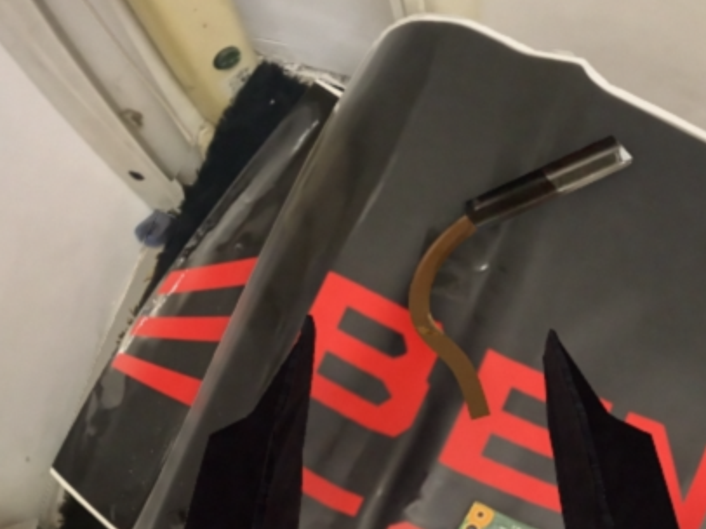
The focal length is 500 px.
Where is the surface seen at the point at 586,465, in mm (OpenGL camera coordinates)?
(36, -33, -70)

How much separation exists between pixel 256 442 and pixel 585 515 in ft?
0.180

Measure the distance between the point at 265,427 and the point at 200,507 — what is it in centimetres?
1.8

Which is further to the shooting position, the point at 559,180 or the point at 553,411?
the point at 559,180

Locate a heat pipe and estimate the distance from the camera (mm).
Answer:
(534, 194), 202 mm

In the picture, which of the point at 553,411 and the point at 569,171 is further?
the point at 569,171

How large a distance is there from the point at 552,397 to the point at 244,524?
0.063 metres

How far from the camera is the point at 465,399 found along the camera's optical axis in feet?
0.624

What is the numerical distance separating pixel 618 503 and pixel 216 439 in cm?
6.5

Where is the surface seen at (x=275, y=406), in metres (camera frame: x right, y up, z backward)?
(-0.014, -0.025, -0.088)

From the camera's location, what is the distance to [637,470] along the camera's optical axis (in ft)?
0.217

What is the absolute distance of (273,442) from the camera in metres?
0.081

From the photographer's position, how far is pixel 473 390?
190 mm

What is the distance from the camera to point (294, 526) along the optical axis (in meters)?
0.087

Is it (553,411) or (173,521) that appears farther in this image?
(173,521)

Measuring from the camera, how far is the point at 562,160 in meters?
0.204

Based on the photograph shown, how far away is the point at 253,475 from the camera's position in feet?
0.247

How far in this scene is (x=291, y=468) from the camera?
0.089 m
